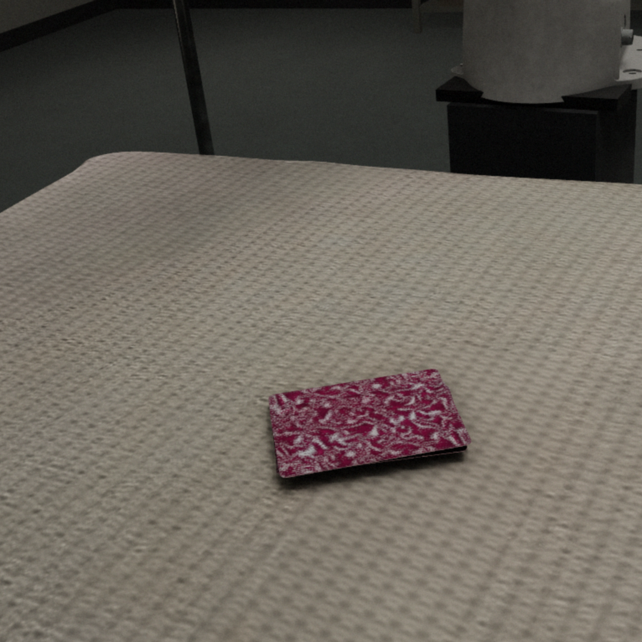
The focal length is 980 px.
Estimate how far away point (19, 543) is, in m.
0.42
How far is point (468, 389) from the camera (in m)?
0.49
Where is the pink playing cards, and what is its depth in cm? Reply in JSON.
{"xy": [398, 421], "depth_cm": 45.8}
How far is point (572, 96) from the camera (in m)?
0.86
